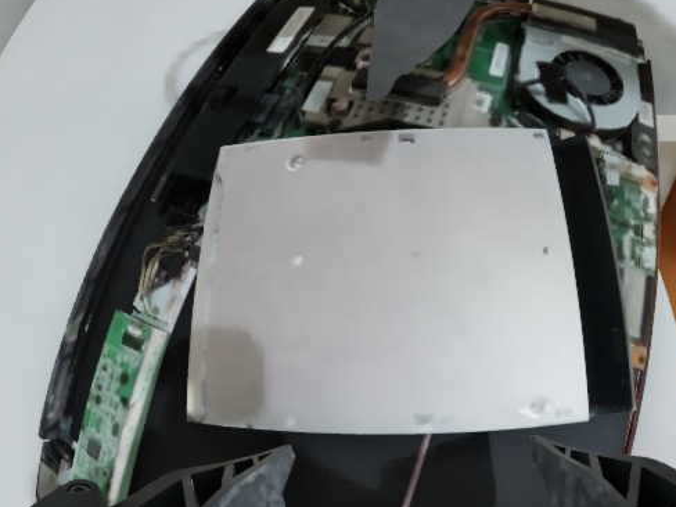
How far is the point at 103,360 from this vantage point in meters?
0.144

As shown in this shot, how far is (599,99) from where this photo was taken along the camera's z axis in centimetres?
14.9

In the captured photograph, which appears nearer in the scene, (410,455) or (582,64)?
(410,455)

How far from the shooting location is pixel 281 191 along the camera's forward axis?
14.3cm

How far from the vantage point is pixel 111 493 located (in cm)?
12.6

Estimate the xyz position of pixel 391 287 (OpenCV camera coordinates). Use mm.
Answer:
(16, 10, 123)

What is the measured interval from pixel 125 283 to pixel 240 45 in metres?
0.144

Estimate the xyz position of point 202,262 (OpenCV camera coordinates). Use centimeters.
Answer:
(-4.8, 0.3, 13.9)

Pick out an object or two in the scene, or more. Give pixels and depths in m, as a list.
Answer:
- silver disc drive (470, 222): 0.125 m

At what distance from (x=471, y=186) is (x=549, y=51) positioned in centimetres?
9.7

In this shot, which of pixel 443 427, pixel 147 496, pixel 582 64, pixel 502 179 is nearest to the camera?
pixel 147 496

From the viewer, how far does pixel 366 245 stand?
5.09 inches

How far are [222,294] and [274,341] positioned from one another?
25 millimetres

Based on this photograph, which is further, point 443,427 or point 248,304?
point 248,304

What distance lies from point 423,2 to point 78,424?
0.215 m

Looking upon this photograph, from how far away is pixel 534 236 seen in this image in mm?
119

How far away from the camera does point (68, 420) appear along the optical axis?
0.514ft

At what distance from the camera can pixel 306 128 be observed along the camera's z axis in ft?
0.570
